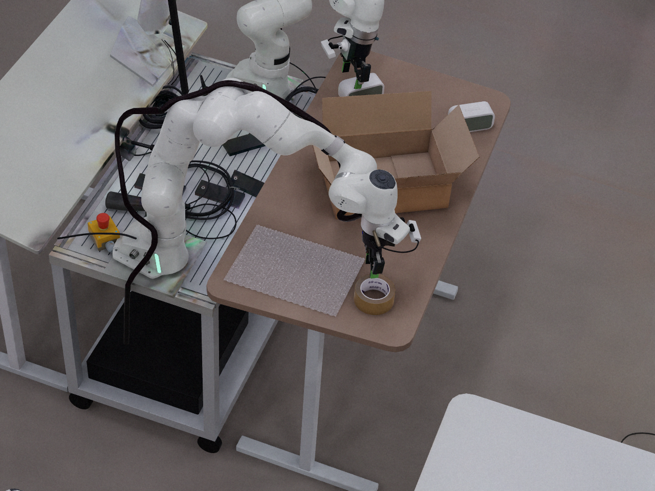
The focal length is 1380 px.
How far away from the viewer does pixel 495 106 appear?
447.3cm

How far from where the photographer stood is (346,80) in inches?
173.80

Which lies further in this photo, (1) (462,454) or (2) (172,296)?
(2) (172,296)

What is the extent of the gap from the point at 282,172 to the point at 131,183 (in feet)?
1.611

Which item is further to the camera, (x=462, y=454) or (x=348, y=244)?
(x=348, y=244)

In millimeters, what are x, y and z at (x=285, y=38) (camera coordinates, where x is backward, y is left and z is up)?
(-4446, 136, 668)

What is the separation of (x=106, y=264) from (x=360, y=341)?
2.726 ft

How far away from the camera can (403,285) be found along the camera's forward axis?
12.830 feet

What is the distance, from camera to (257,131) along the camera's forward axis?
3.556 meters

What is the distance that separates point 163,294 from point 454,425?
961mm

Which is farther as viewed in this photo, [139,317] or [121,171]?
[139,317]

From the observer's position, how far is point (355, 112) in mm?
4152

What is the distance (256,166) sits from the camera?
14.472 ft

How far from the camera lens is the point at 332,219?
407.8cm

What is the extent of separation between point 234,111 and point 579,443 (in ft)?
4.093

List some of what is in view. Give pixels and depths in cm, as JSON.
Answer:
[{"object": "bubble wrap", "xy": [265, 259], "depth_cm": 394.8}]

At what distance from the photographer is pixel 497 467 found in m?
3.535

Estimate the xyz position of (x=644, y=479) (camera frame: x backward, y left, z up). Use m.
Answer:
(-3.533, -0.813, -0.601)
